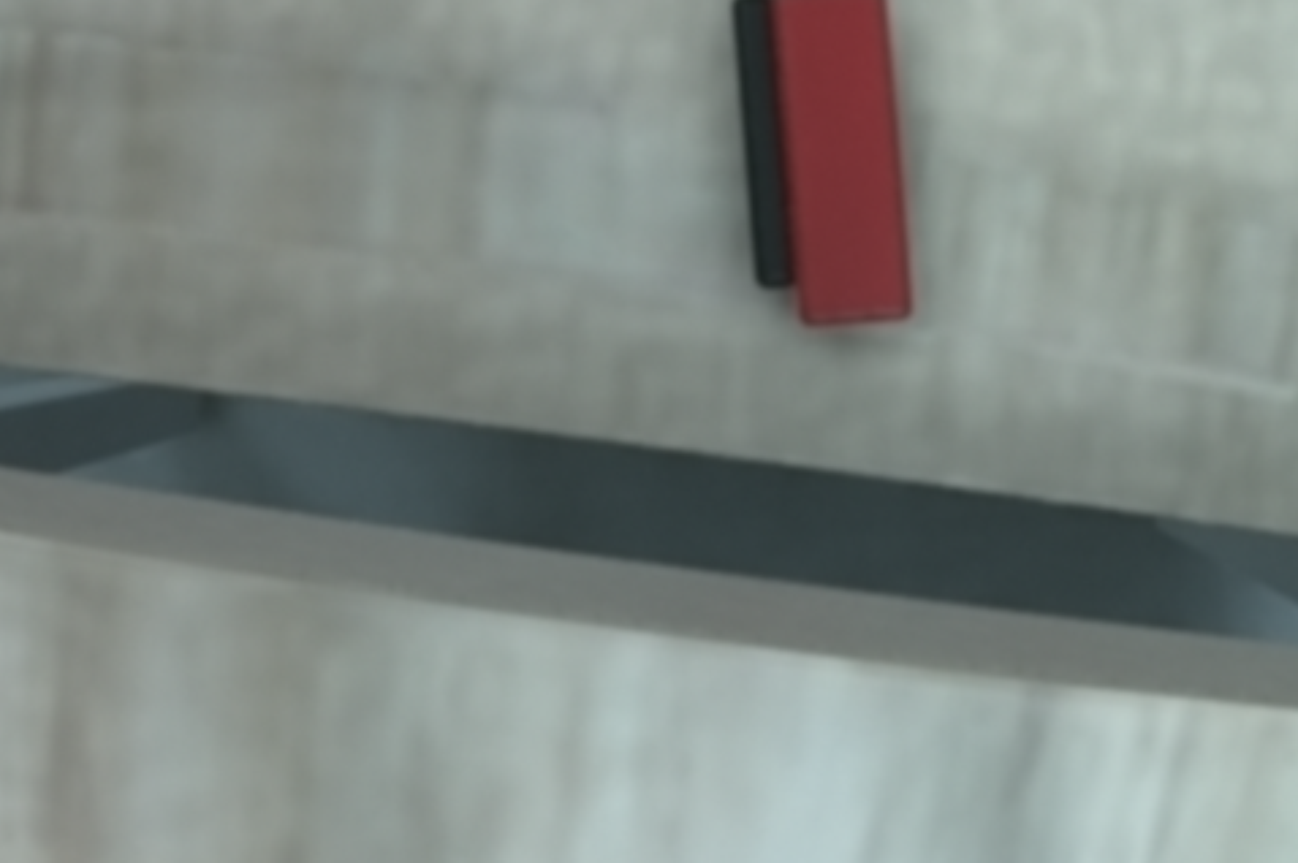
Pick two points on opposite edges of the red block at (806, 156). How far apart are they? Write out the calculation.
True span ≈ 1.5 cm
Opposite edges: (744, 162), (900, 148)
Span in pixels = √((900 − 744)² + (162 − 148)²) = 157 px
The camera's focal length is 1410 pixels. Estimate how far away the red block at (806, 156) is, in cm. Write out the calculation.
Depth = focal length × true span ÷ span in pixels = 1410 × 1.5 ÷ 157 = 13.5 cm
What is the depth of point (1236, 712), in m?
0.103
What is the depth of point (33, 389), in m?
0.640
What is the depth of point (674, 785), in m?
0.103
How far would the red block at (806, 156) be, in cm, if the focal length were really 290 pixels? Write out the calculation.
Depth = focal length × true span ÷ span in pixels = 290 × 1.5 ÷ 157 = 2.8 cm
